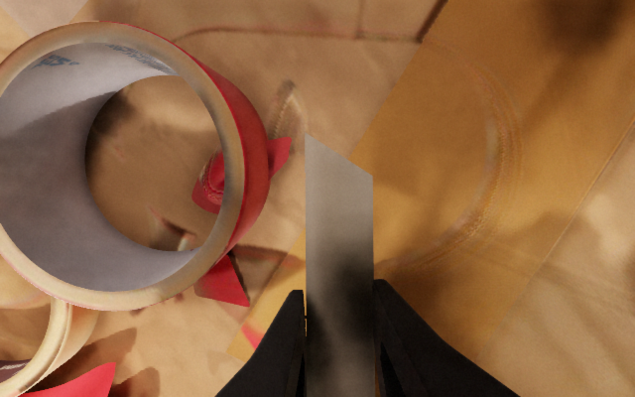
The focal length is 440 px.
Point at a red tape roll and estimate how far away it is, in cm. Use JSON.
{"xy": [63, 77], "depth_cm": 14.9}
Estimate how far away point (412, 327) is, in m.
0.08
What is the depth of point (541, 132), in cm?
17.1
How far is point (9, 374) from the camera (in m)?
0.18
